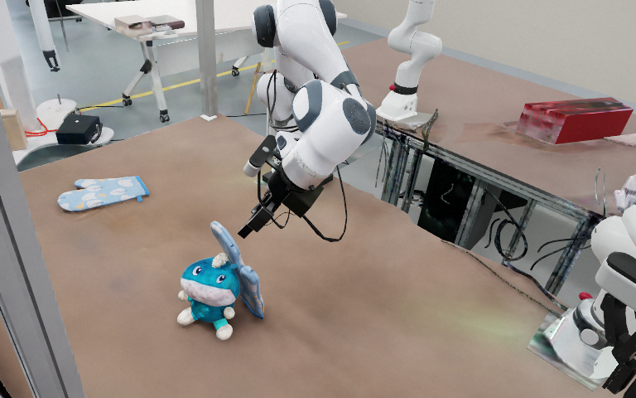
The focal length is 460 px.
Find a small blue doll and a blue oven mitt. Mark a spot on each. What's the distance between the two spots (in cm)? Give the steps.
Small blue doll: at (219, 292), depth ≈ 103.1 cm
Blue oven mitt: at (222, 234), depth ≈ 103.6 cm
Gap in the image plane ≈ 13.0 cm
Depth gap = 103.6 - 103.1 = 0.5 cm
Distance = √(gap in the image plane² + depth gap²) = √(13.0² + 0.5²) = 13.0 cm
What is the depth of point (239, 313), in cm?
117.6
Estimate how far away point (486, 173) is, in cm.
195.9
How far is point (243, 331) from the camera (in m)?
1.133
